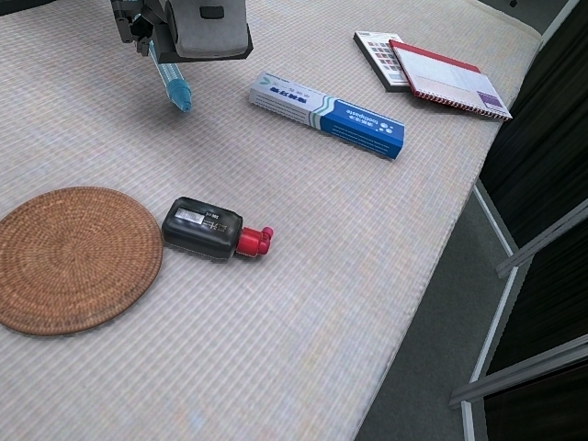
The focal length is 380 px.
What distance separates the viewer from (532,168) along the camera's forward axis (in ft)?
4.33

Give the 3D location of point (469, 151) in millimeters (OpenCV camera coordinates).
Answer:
(280, -111, 608)

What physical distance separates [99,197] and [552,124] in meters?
1.39

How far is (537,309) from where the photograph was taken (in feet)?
3.37

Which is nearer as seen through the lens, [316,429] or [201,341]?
[316,429]

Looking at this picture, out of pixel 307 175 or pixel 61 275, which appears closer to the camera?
pixel 61 275

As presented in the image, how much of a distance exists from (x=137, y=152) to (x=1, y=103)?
176 mm

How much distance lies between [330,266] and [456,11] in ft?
2.87

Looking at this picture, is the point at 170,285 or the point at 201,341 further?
the point at 170,285

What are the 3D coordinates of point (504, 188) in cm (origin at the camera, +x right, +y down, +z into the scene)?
(79.7, -12.0, 143.7)

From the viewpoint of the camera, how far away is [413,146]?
1.912ft

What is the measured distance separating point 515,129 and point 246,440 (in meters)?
1.47

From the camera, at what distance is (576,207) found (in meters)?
1.16

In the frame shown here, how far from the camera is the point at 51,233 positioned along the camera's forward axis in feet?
1.18

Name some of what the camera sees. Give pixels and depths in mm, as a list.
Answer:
- brown round woven coaster [61,276]: 337 mm
- small black bottle [200,233]: 367 mm

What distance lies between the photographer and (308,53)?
0.68m

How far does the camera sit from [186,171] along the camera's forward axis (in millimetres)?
453

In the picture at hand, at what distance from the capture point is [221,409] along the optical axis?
12.22 inches
